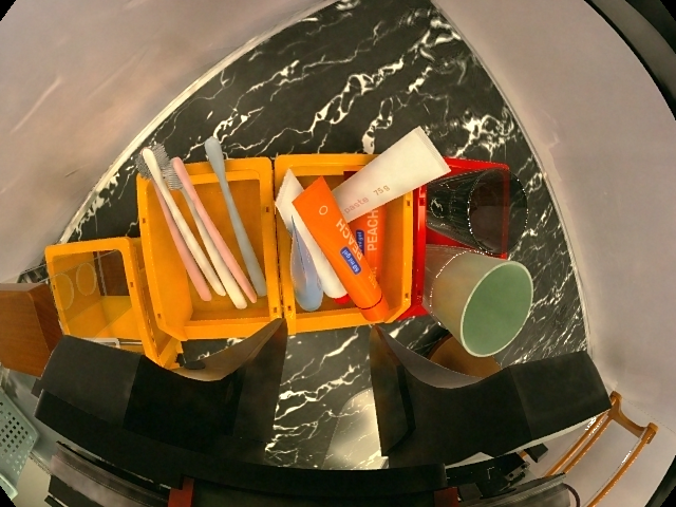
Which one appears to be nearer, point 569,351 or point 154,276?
point 154,276

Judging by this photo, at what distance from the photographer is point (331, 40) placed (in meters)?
0.269

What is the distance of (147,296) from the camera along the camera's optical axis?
24.2 cm

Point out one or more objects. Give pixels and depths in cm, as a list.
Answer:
- white toothpaste tube (416,167): 21.0 cm
- light blue toothbrush (255,269): 27.5 cm
- orange toothpaste tube (341,241): 23.7 cm
- green cup (501,300): 25.0 cm
- pink toothbrush (170,171): 17.0 cm
- dark clear cup (501,212): 26.2 cm

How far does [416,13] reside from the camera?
0.278 meters

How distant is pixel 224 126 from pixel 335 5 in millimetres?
210

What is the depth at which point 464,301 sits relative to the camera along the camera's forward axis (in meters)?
0.198

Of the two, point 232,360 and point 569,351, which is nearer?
point 232,360

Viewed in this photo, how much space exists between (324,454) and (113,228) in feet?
1.484

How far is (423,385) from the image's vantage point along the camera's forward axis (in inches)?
2.66

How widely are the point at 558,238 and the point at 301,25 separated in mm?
521

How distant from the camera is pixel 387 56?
0.285 meters

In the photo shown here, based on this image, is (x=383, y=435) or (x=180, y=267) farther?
(x=180, y=267)

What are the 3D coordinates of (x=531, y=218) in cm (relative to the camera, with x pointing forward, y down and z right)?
(37.5, -5.6, 30.9)

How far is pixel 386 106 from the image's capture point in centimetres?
29.8

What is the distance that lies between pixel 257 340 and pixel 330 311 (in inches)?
8.01

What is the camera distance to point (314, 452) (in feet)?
1.240

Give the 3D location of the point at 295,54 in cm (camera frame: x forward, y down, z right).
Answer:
(26.5, -22.8, -4.9)
